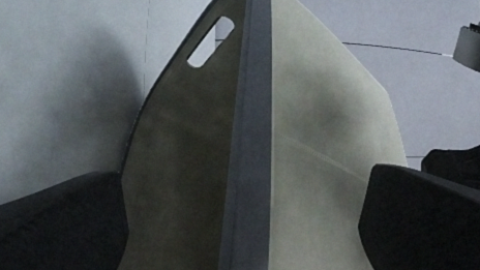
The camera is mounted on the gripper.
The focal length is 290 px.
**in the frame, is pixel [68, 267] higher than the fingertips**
no

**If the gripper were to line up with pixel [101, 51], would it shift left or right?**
left

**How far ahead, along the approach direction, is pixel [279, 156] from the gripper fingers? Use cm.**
4.7

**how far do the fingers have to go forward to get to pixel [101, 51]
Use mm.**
226

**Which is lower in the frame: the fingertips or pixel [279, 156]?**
the fingertips

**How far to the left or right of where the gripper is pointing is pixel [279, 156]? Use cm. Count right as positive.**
1.6

